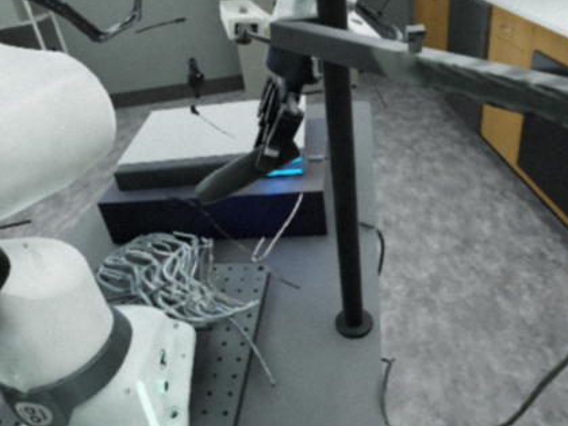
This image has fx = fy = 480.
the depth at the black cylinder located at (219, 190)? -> 0.64 m, roughly.
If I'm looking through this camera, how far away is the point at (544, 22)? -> About 2.05 m.
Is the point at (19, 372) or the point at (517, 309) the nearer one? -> Pretty sure it's the point at (19, 372).
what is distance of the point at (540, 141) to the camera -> Its depth is about 2.20 m.
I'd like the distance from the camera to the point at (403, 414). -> Close to 1.59 m.
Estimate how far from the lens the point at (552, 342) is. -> It's 1.75 m away.
